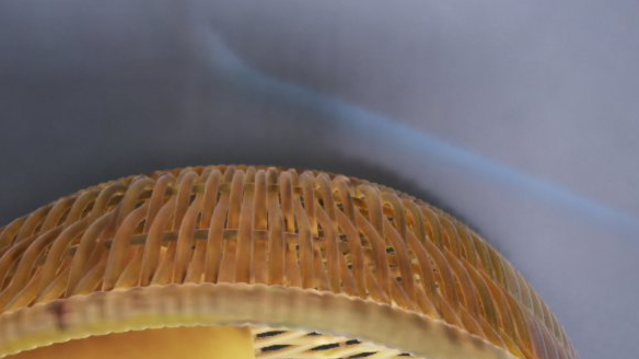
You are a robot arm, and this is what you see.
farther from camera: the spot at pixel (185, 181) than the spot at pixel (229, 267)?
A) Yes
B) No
A) Yes
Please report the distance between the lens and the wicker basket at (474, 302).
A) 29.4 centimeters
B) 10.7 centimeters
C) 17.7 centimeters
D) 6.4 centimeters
C) 17.7 centimeters
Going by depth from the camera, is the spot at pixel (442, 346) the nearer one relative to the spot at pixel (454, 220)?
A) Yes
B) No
A) Yes
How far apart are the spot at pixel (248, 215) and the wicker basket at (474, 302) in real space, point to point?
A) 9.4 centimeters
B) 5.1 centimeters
B) 5.1 centimeters
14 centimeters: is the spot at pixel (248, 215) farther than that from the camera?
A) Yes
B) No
A) Yes
